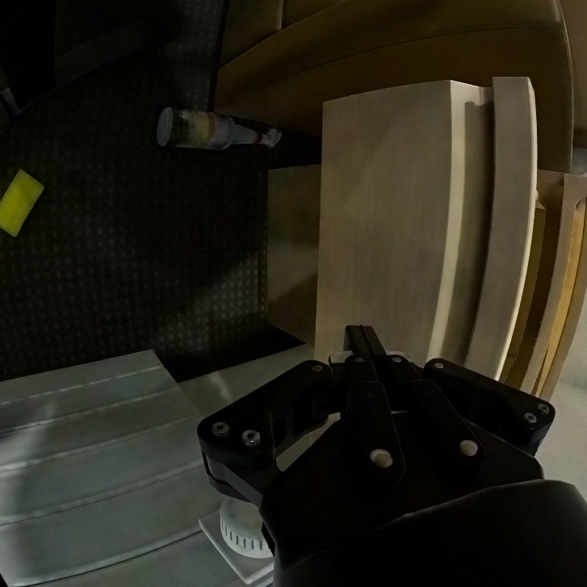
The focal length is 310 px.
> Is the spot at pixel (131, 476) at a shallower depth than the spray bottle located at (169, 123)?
yes
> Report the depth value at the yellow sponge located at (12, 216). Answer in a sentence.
The depth is 39.4 cm.
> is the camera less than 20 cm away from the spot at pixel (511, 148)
yes
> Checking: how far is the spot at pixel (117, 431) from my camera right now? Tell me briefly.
Depth: 30.3 cm.
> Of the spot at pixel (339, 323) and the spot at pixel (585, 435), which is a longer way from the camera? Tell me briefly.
the spot at pixel (585, 435)
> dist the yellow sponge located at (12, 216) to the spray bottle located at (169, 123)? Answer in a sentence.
I'd say 35.9 cm.
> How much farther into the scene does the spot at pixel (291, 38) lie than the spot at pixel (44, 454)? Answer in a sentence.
My estimate is 10.7 cm.
